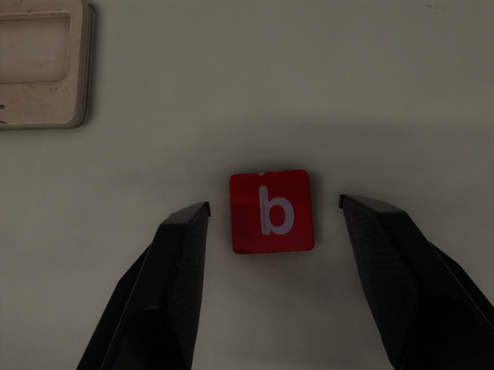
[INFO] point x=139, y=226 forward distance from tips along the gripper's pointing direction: 13mm
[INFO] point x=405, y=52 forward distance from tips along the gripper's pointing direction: 57mm
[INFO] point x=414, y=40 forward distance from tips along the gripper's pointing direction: 61mm
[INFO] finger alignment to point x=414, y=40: 66mm to the right, then 48mm up
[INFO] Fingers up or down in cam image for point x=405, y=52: up
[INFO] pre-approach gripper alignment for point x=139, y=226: 56mm to the left, then 21mm down
